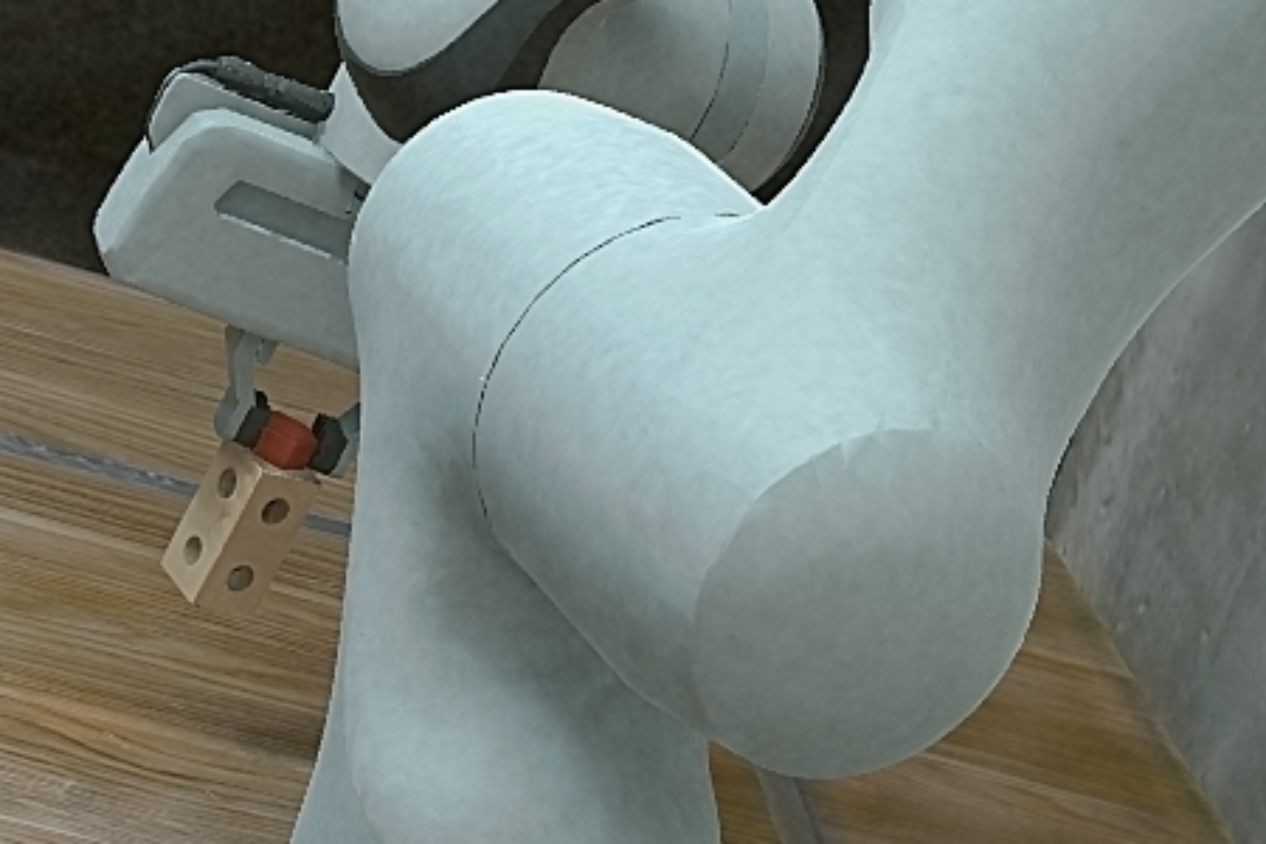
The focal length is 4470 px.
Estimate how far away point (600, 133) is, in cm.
116.5
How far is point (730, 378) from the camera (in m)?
1.05
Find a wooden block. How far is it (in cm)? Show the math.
Position in the image: (203, 555)
Edges: (197, 607), (271, 464)
Size in pixels = sqrt((271 - 197)^2 + (607 - 464)^2) = 161 px
Real size: about 6.3 cm
Distance from the camera = focal length * real size / size in pixels = 4470 * 6.3 / 161 = 174.9 cm
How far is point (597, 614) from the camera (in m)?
1.07
